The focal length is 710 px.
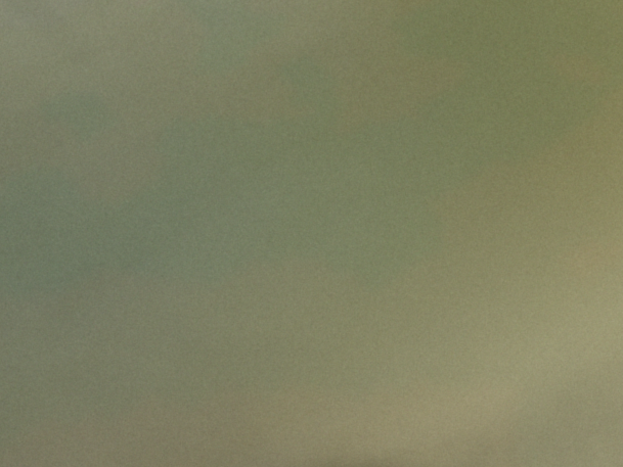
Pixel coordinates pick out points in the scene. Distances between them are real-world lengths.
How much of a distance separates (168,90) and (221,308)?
0.097 m

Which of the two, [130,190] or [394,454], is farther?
[130,190]

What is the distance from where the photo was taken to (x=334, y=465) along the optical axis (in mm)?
187

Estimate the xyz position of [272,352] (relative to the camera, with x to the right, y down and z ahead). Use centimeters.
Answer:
(-1.1, 3.5, 20.8)

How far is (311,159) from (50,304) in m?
0.098

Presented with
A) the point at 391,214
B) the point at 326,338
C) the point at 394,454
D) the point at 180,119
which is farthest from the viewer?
the point at 180,119

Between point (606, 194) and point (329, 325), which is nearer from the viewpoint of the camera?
point (329, 325)

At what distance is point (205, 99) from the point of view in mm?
268

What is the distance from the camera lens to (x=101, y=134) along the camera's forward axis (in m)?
0.260

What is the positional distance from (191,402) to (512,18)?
7.77 inches

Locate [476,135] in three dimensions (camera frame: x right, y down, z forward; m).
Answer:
(0.059, -0.035, 0.253)

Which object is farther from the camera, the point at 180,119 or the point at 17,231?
the point at 180,119

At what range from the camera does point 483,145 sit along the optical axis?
9.85 inches

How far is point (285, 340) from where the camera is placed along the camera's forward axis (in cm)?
20.9

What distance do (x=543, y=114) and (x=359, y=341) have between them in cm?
11.4

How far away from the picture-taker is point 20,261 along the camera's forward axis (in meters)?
0.230

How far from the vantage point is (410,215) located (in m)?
0.234

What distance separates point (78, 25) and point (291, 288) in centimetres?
15.2

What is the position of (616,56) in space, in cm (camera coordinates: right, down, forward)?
(11.8, -6.8, 27.4)

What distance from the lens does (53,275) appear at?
0.226 m

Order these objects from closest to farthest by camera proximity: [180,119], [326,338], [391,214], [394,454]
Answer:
1. [394,454]
2. [326,338]
3. [391,214]
4. [180,119]

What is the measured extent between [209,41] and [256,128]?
0.051 metres

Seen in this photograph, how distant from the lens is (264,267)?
8.85 inches
